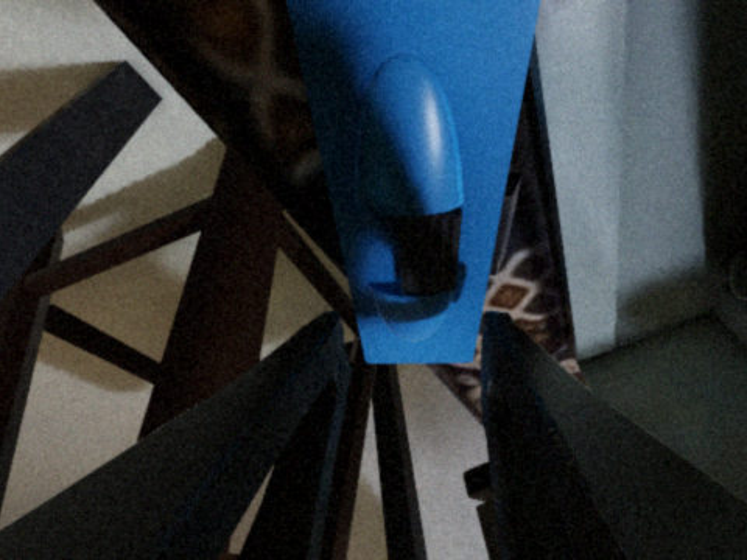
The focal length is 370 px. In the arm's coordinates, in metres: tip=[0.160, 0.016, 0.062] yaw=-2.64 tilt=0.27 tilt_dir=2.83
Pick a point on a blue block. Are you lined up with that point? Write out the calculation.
Blue block: pixel (420, 285)
Going straight down, the gripper lands at: (406, 301)
Gap right in the image ≈ 0.003 m
Gap up in the image ≈ 0.005 m
Image right, in the arm's axes = (cos(yaw), sin(yaw)) = (cos(-2.64), sin(-2.64)) = (-0.877, -0.481)
Image up, in the arm's axes = (-sin(yaw), cos(yaw)) = (0.481, -0.877)
Move = gap right × image right + gap up × image up = 0.003 × (-0.877, -0.481) + 0.005 × (0.481, -0.877) = (0.000, -0.006) m
Target = tip + move = (0.160, 0.016) + (0.000, -0.006) = (0.160, 0.010) m
Distance to move = √(0.000² + (-0.006)²) = 0.006 m
Lined up (within 0.02 m)? 0.006 < 0.02, so yes
